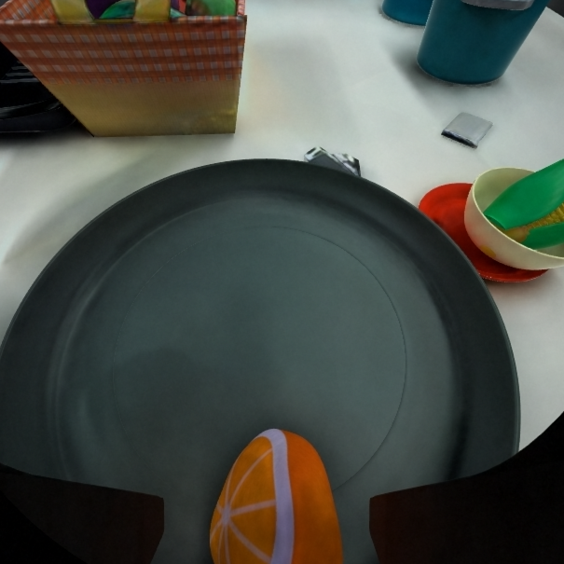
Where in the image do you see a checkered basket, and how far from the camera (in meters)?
[114, 97], 0.250 meters

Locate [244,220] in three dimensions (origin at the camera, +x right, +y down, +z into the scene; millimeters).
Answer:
(-29, -47, 222)

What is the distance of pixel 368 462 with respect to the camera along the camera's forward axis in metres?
0.142

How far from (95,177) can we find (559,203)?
1.129 ft

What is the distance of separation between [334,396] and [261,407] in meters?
0.039

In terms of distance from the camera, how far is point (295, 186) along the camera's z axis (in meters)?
0.222

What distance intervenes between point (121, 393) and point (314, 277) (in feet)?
0.434

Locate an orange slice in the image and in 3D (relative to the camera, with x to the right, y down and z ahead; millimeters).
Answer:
(281, 533), at (0, 79, 92)

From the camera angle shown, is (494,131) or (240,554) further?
(494,131)

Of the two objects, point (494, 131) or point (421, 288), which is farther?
point (494, 131)

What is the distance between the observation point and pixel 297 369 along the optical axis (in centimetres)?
16.5

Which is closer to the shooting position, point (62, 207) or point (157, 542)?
point (157, 542)

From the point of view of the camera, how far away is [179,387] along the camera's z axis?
159 mm

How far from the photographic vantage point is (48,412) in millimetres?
146

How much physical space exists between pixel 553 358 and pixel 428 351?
0.258ft

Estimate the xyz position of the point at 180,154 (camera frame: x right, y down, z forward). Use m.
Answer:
(-0.098, -0.123, 0.276)

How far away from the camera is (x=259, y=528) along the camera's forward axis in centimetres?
9.5

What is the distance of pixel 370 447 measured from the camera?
0.477ft

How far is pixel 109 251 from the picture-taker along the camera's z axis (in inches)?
7.56
